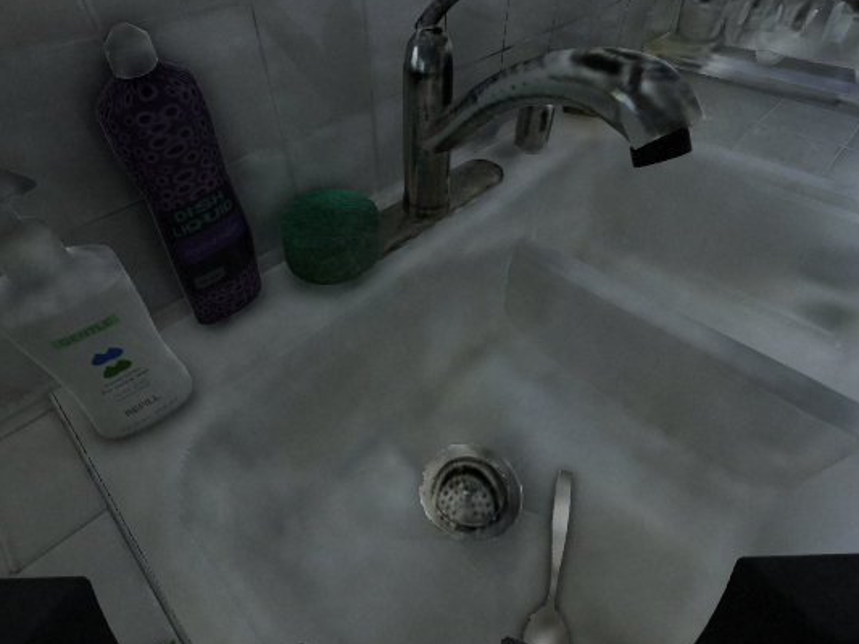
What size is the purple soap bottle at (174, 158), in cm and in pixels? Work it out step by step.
Physical size ≈ 22.9 cm
Edge pixels: (114, 26), (243, 308)
Size in the image = √((243 − 114)² + (308 − 26)²) = 310 px
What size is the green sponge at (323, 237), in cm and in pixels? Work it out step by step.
Physical size ≈ 9.4 cm
Edge pixels: (280, 239), (380, 235)
Size in the image = √((380 − 280)² + (239 − 235)²) = 100 px
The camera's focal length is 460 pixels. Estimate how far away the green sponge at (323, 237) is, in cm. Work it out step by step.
Distance from the camera = focal length × physical size ÷ size in the image = 460 × 9.4 ÷ 100 = 43.2 cm
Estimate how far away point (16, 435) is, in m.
0.36
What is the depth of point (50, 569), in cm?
29.2
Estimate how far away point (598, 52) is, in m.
0.27
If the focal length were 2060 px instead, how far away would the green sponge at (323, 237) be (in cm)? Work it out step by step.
Distance from the camera = focal length × physical size ÷ size in the image = 2060 × 9.4 ÷ 100 = 193.6 cm
